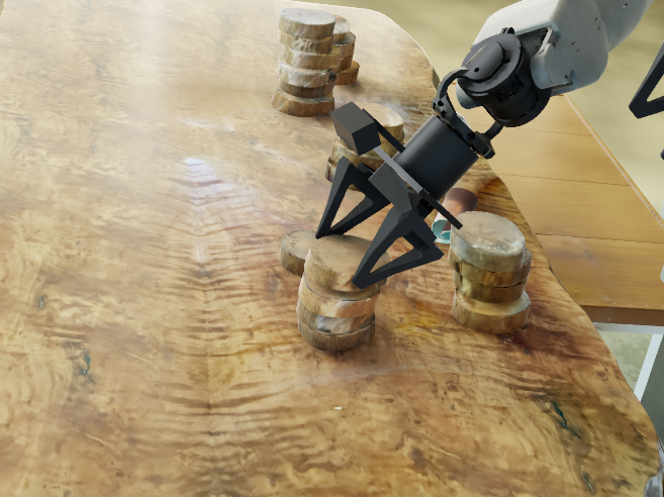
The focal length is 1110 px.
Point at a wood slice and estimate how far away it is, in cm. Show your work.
Pixel: (500, 247)
Edge pixels: (449, 236), (525, 247)
Apparent size = √((525 - 449)² + (247 - 236)²) = 77 px
Physical size ≈ 7.3 cm
Depth = focal length · physical size / apparent size = 1110 · 7.3 / 77 = 105.2 cm
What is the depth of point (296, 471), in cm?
84.2
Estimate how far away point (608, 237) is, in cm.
202.1
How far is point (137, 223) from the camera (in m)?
1.13
